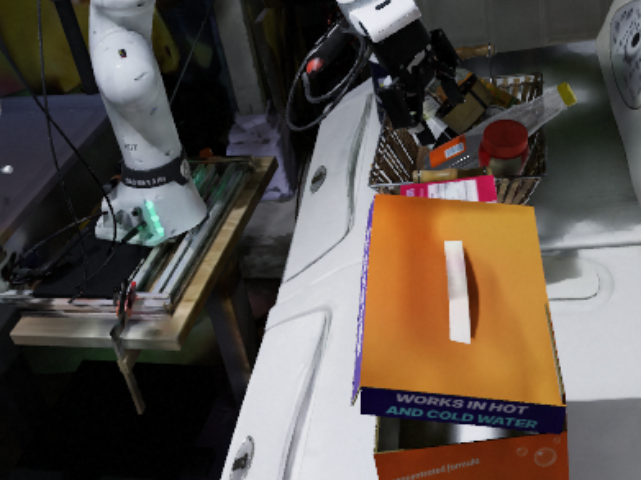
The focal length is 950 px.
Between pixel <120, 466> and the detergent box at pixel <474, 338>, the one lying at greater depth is pixel <120, 466>.
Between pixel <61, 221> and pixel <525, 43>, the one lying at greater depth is pixel <525, 43>.
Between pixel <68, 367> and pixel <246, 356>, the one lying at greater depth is pixel <68, 367>.
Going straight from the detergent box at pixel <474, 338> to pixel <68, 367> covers 7 feet.
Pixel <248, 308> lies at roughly 6 feet from the camera.
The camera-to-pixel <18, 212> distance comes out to 6 feet.
